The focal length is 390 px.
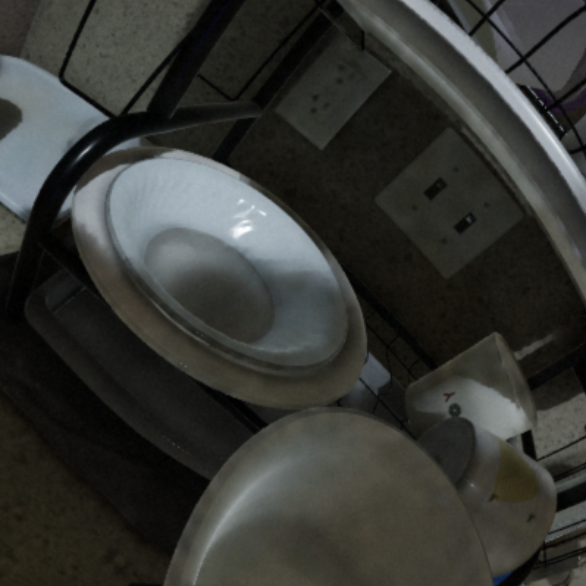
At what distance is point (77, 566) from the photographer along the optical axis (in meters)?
0.15

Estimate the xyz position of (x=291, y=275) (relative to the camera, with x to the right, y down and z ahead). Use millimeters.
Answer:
(-1, -14, 309)

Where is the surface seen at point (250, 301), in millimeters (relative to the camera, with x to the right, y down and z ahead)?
(-30, 6, 279)

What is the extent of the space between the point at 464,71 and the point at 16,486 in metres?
0.30

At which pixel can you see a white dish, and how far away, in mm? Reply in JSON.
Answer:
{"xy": [153, 219], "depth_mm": 255}

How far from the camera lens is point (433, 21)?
122mm

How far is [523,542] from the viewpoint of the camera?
0.21 meters

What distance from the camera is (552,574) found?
43.7 centimetres

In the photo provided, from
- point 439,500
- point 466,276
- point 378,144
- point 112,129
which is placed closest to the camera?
point 439,500

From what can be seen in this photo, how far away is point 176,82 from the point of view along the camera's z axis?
0.19 m

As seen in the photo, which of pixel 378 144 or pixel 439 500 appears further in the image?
pixel 378 144

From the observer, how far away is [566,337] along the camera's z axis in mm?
380

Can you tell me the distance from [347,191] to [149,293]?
28.5cm

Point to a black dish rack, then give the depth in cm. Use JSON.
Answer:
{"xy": [190, 53], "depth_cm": 17.9}

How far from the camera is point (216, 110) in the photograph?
26.2cm

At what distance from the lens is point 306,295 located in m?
0.30

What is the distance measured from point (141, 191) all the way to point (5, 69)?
1.216ft

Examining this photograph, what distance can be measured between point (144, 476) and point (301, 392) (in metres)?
0.11

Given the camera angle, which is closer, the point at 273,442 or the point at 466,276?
the point at 273,442
